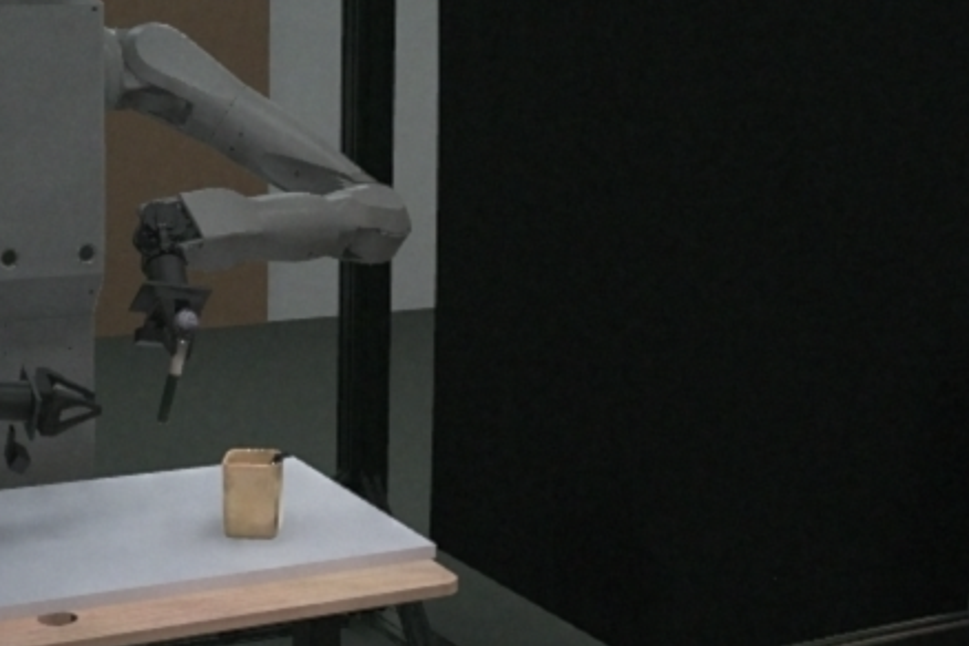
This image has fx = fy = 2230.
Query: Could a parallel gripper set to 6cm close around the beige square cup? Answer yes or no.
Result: no
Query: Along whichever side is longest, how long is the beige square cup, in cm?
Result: 13
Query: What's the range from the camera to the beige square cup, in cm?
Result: 308
